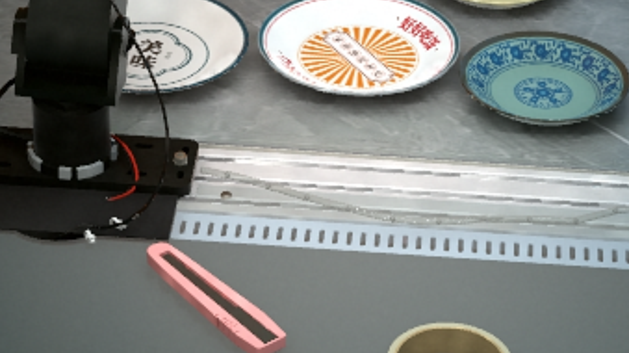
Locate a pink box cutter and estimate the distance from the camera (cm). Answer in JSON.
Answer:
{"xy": [173, 262], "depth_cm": 182.0}

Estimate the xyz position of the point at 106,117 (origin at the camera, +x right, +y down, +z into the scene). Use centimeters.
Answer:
(-16.6, -4.7, 190.4)

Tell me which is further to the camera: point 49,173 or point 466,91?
point 466,91

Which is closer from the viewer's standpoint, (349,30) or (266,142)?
(266,142)

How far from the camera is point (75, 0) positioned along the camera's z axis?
1864 mm

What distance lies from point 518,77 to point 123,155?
0.362 metres

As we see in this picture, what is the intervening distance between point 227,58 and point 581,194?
34.0 cm

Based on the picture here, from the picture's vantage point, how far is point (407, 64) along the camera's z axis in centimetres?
207.6

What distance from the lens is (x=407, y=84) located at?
2.040m

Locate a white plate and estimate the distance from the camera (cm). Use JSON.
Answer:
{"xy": [305, 41], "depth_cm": 210.3}

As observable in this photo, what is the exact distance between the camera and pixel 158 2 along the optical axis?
2.134 m

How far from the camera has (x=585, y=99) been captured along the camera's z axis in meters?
2.035

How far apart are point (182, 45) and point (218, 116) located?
0.356 ft

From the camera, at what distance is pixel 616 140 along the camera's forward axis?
1.994 metres

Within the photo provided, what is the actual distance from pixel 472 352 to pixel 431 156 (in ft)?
0.881

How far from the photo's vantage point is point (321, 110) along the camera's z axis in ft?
6.633

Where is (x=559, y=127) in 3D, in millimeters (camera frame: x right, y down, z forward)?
(208, -42, 2009)

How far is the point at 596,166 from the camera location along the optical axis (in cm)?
196.1

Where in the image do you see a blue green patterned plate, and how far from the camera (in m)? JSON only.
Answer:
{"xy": [544, 64], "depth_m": 2.080}
